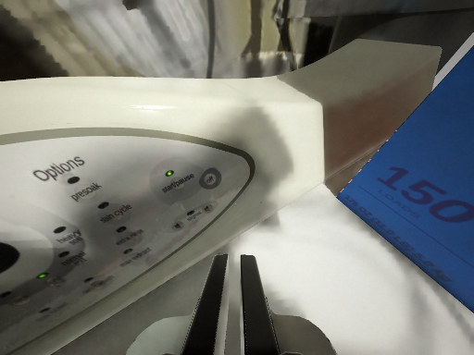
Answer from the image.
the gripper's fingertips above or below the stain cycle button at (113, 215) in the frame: below
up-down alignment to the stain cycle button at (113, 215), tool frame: up by 19 mm
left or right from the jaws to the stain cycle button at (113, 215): left
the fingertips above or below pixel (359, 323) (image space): above
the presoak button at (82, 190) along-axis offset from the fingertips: 24 mm
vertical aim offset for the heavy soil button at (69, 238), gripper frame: up by 4 mm
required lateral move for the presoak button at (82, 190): left
